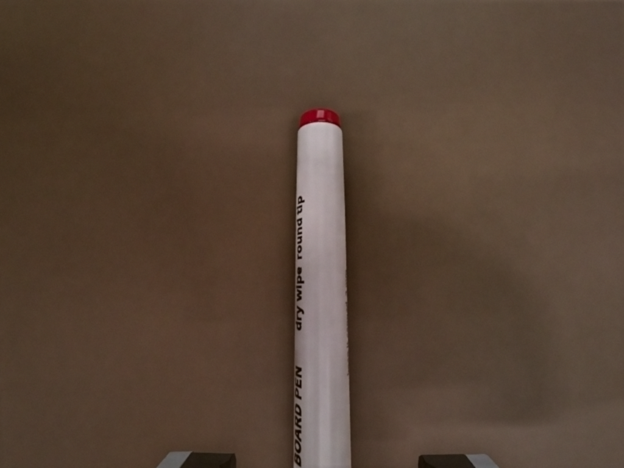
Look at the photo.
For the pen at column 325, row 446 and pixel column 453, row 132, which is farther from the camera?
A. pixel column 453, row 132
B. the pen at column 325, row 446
A
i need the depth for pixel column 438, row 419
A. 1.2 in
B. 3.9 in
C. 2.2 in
B
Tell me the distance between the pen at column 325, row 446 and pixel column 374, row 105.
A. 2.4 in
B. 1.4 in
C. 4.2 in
C
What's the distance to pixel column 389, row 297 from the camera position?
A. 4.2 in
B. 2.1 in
A
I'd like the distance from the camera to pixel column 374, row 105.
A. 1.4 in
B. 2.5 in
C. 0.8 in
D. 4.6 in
D
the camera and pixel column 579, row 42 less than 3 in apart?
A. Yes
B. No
B
